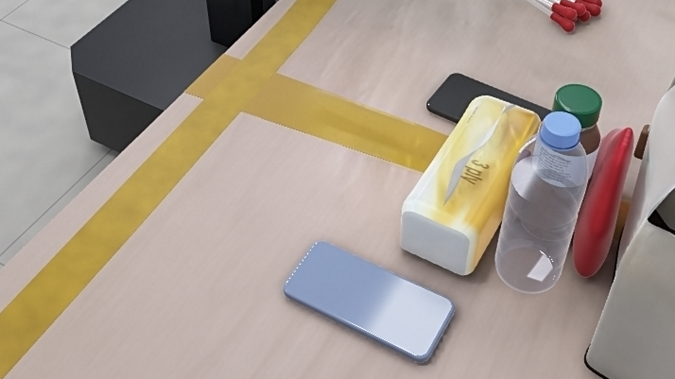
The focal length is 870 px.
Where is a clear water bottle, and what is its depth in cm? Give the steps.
Pixel: (547, 191)
Edge pixels: (504, 206), (575, 223)
Size in pixels = sqrt((575 - 504)**2 + (223 - 206)**2) = 73 px
Actual size ~ 6.4 cm
Depth = focal length * actual size / size in pixels = 870 * 6.4 / 73 = 76.3 cm
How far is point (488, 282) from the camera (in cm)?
85.0
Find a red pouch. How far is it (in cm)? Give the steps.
Pixel: (599, 218)
Edge pixels: (582, 276), (619, 128)
Size in pixels = sqrt((619 - 582)**2 + (276 - 128)**2) = 153 px
Actual size ~ 15.0 cm
Depth = focal length * actual size / size in pixels = 870 * 15.0 / 153 = 85.3 cm
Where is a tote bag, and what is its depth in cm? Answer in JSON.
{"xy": [659, 322], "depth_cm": 68.5}
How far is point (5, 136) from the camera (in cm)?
206.8
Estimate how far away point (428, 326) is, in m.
0.80
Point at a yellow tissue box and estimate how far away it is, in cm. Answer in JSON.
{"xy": [463, 180], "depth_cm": 85.3}
